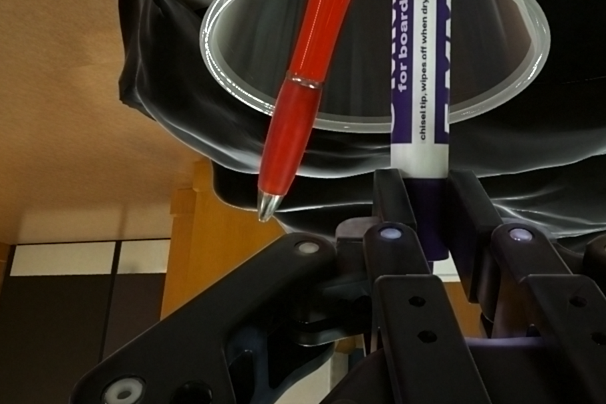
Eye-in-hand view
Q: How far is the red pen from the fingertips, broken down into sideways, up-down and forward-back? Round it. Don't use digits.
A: Four centimetres left / two centimetres up / three centimetres forward
